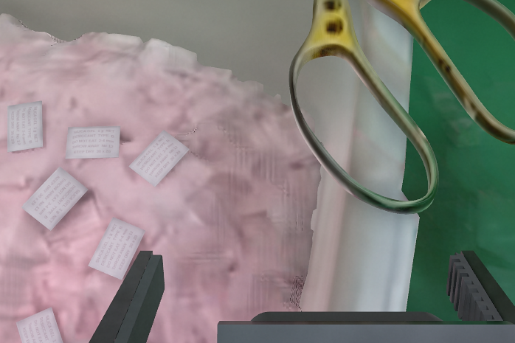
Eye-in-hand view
Of the two candidates, the spot at pixel <120, 238> and the yellow handled scissors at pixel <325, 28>, the one nearest the TCP is the yellow handled scissors.
Along the tool axis, the spot at pixel <488, 116> sits beyond the tool tip by 7cm.
With respect to the gripper tips, the lateral displacement of the spot at pixel <460, 186> is 17cm to the right.
In the tool frame, the spot at pixel <488, 116>'s up/down displacement from the approach line is 3cm up.
With respect to the gripper tips, the lateral displacement of the spot at pixel <488, 116> is 7cm to the right.
In the pointing direction, the distance still to close between the jaws and the spot at pixel <460, 186> is 38cm.
